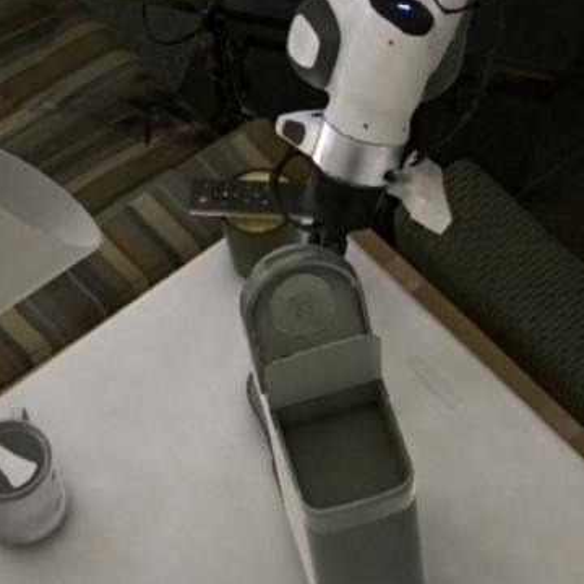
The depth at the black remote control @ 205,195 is 2.7m.
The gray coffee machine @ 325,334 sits 2.3m from the camera.
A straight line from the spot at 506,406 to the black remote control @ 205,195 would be 0.4m long.
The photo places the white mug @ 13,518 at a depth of 2.6m.
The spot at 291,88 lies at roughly 3.8m from the camera.
